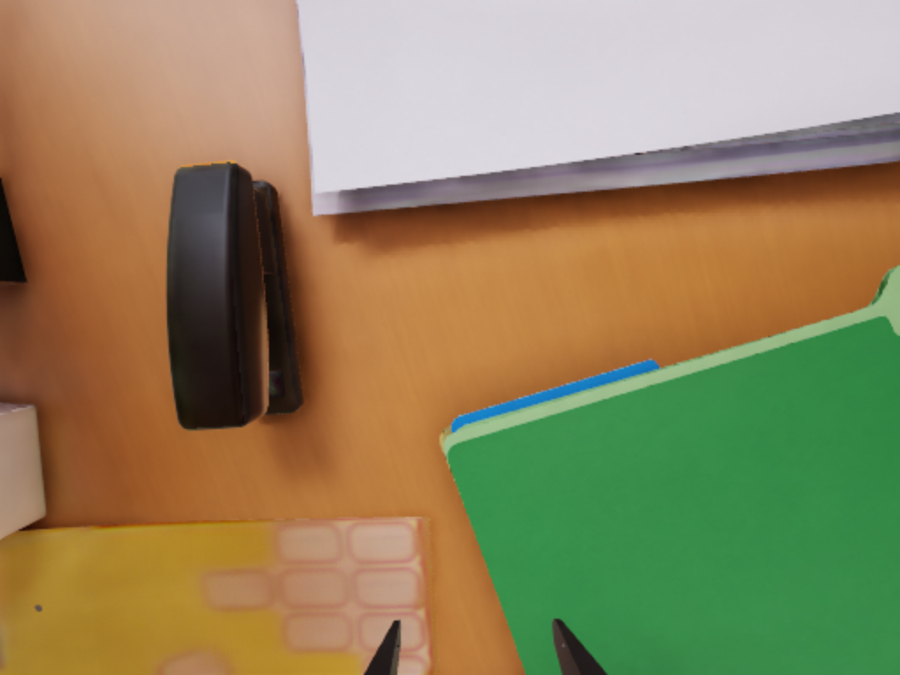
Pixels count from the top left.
In the gripper's frame, the black stapler at column 222, row 359 sits relative to its pointing line, up or down, at 7.2 cm up.
The forward offset of the paper sheets at column 862, row 130 from the gripper's fingertips along the tool axis is 6.5 cm.
The distance separating the blue folder at column 512, row 405 from the fingertips is 8.6 cm.
From the fingertips, the distance to the point at column 297, row 545 comes to 15.4 cm.
